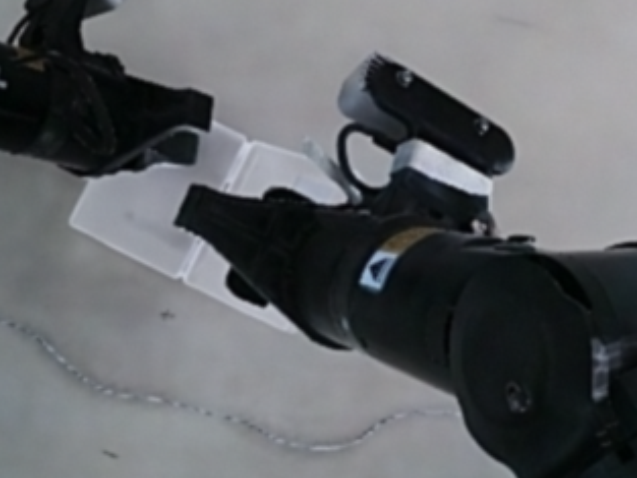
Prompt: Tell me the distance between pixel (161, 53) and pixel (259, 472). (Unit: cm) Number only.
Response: 30.6

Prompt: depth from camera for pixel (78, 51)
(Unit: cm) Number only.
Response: 36.9

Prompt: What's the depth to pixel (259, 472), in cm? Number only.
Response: 46.1

